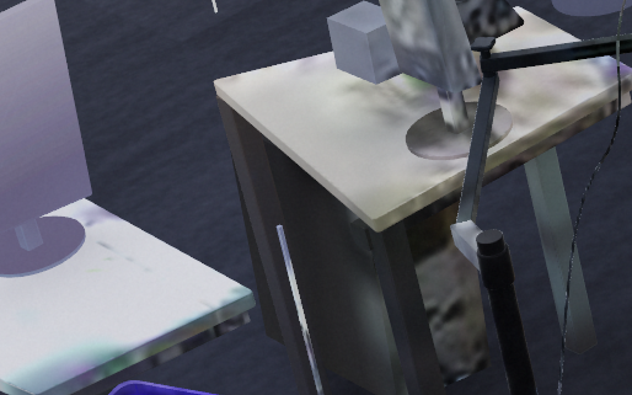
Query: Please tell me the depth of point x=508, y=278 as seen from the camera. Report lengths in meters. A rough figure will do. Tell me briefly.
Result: About 3.6 meters from the camera.
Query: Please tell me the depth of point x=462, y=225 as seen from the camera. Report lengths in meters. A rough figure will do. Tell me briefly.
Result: About 3.9 meters from the camera.
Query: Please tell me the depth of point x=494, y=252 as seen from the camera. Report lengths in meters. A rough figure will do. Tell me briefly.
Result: About 3.6 meters from the camera.
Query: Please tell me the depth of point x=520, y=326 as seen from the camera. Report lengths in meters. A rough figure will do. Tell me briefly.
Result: About 3.7 meters from the camera.
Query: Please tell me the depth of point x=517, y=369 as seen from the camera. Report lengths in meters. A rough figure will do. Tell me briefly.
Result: About 3.7 meters from the camera.
